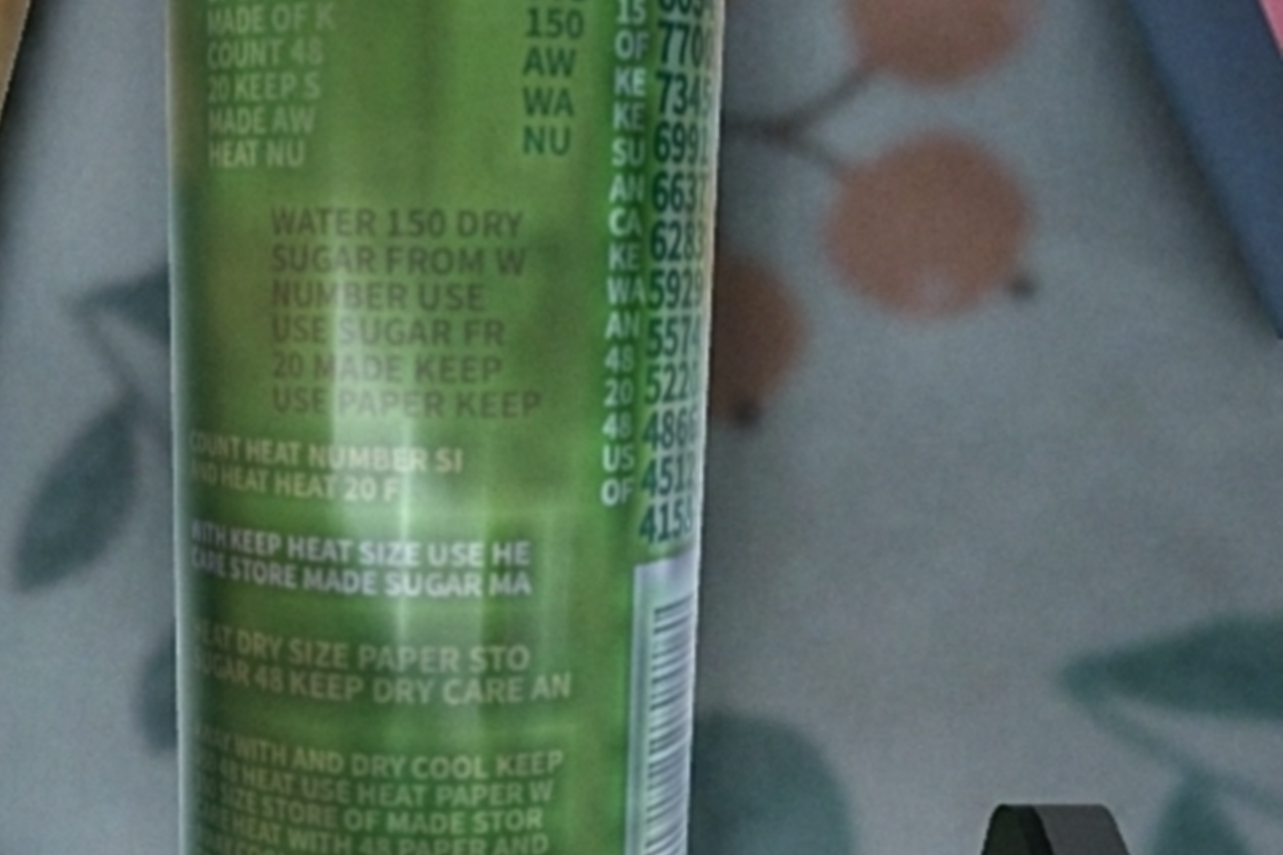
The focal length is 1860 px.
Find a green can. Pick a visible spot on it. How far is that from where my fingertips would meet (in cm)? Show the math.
Where the fingertips would meet: pixel (393, 831), depth ≈ 14.1 cm
Green can: pixel (445, 773), depth ≈ 18.0 cm
Ahead = object depth − fingertip depth = 18.0 − 14.1 = 3.9 cm
Right of the fingertips ≈ 0.4 cm
Down from the fingertips ≈ -0.1 cm
Straight-line distance = √(ahead² + right² + down²) = √(3.9² + 0.4² + (-0.1)²) = 3.9 cm
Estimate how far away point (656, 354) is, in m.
0.18
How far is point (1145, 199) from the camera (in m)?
0.21
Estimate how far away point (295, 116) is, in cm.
17.0
